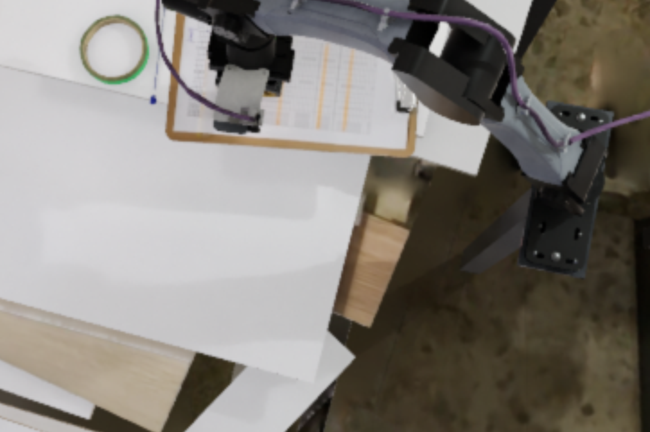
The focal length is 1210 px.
Where along the depth axis is the green tape roll at <117, 20>, counting from the camera? Round it. Don't use digits.

five feet

